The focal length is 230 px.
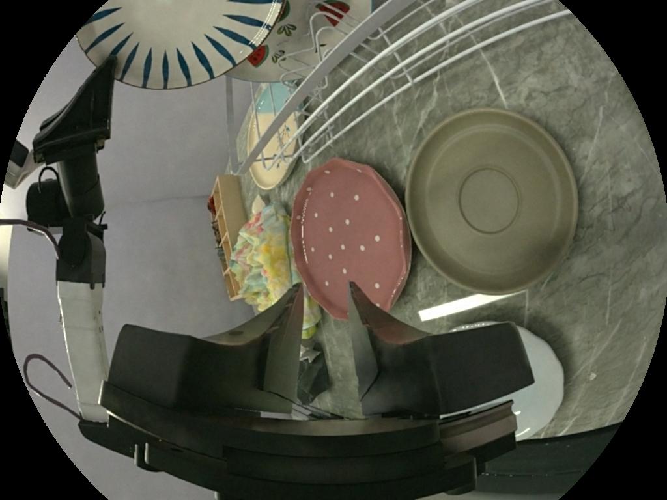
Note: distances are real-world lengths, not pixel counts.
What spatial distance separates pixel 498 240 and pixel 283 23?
0.990ft

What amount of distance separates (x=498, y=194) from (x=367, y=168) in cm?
12.2

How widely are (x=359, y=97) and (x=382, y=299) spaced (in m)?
0.201

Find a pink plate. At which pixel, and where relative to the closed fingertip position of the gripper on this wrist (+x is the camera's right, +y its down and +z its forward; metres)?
(328, 239), offset (-0.001, -0.029, 0.160)

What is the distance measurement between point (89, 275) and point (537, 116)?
0.449m

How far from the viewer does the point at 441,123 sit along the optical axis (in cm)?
15.1

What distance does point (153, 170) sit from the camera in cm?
48.9

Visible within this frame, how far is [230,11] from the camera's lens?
0.110m

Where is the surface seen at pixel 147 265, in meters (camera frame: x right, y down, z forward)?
(-0.548, 0.045, 0.529)

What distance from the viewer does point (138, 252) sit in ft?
1.712

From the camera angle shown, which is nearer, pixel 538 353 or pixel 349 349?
pixel 538 353

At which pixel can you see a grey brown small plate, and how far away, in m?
[495,210], 0.146 m

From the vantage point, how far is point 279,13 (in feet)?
0.393

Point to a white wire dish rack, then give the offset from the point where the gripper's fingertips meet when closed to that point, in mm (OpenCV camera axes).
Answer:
[322,72], offset (-2, -125, -25)

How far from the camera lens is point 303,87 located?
0.125m

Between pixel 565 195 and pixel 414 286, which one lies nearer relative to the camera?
pixel 565 195

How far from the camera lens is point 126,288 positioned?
467 millimetres

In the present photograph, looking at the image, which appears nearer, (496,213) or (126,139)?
(496,213)

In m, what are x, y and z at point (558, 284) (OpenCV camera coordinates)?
(0.170, 0.026, 0.115)

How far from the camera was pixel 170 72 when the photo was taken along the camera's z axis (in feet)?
0.493
